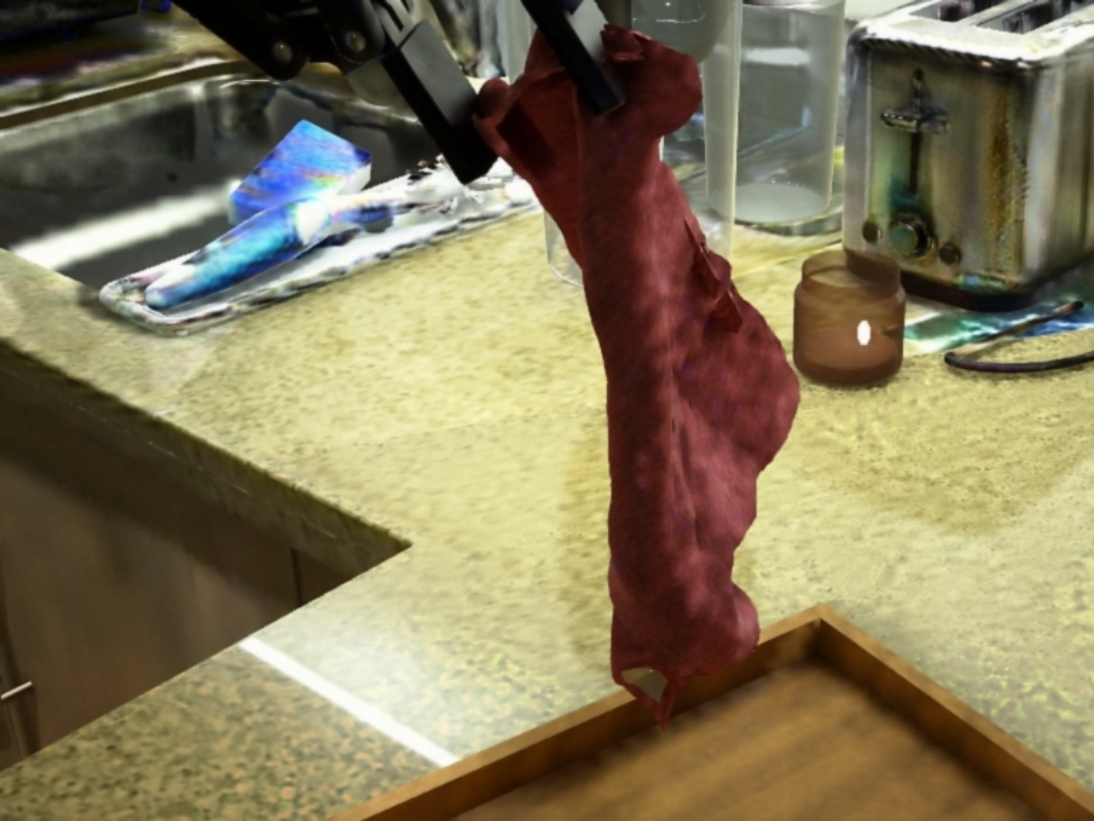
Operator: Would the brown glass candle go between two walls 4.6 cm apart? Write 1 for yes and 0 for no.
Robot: 0
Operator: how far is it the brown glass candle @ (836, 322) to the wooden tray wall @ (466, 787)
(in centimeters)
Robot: 39.0 cm
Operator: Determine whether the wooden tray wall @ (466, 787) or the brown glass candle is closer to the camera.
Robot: the wooden tray wall
